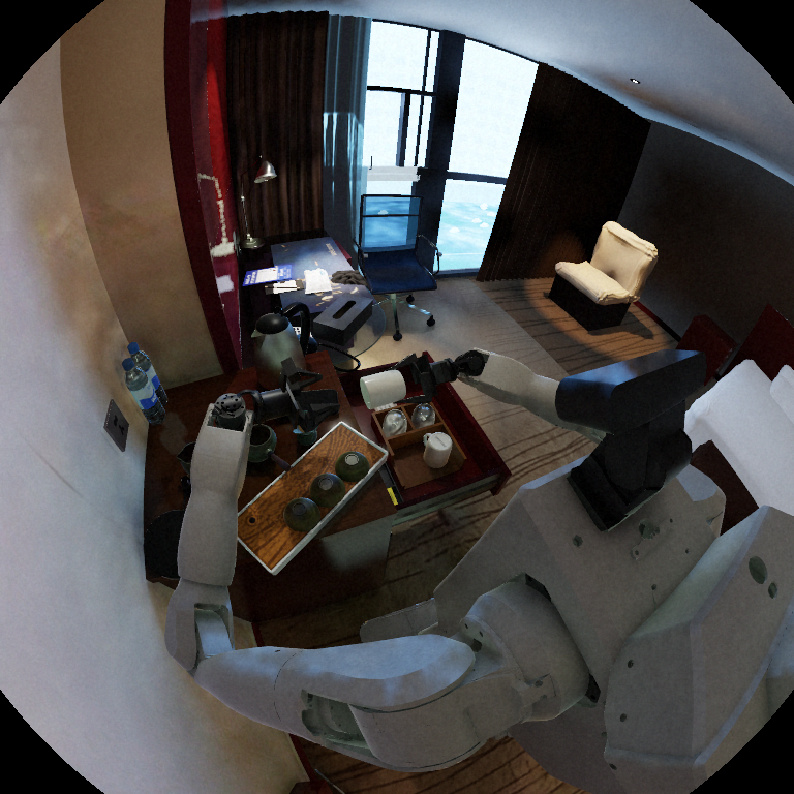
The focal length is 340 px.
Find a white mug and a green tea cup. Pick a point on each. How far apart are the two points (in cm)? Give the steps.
White mug: at (395, 388), depth ≈ 76.4 cm
Green tea cup: at (333, 491), depth ≈ 68.8 cm
Gap across the image ≈ 25.5 cm
Depth gap = 76.4 - 68.8 = 7.6 cm
Distance = sqrt(gap across the image^2 + depth gap^2) = sqrt(25.5^2 + 7.6^2) = 26.6 cm
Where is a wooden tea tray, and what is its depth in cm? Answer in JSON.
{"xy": [272, 547], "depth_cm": 61.1}
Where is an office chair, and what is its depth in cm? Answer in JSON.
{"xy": [396, 275], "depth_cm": 240.4}
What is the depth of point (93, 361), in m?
0.543
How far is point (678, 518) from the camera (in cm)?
22.6
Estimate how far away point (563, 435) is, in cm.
202.8
